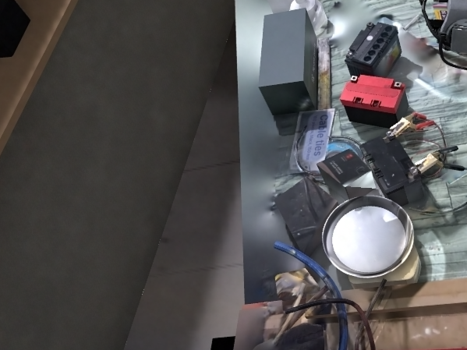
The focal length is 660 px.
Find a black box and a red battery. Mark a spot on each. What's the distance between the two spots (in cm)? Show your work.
Black box: at (312, 210), depth ≈ 128.1 cm
Red battery: at (364, 105), depth ≈ 135.6 cm
Offset across the image ≈ 23.6 cm
Depth offset = 135.6 - 128.1 = 7.5 cm
Distance = √(offset across the image² + depth offset²) = √(23.6² + 7.5²) = 24.8 cm
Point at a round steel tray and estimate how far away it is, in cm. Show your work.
Pixel: (383, 235)
Edge pixels: (321, 236), (413, 236)
Size in pixels = 413 - 321 = 92 px
Real size ≈ 16.2 cm
Distance = focal length × real size / size in pixels = 660 × 16.2 / 92 = 116.2 cm
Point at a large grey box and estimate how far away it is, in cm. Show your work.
Pixel: (281, 48)
Edge pixels: (286, 113), (288, 10)
Size in pixels = √((288 - 286)² + (113 - 10)²) = 103 px
Real size ≈ 24.3 cm
Distance = focal length × real size / size in pixels = 660 × 24.3 / 103 = 155.7 cm
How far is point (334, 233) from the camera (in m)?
1.25
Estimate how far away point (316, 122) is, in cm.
146.7
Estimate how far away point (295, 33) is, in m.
1.51
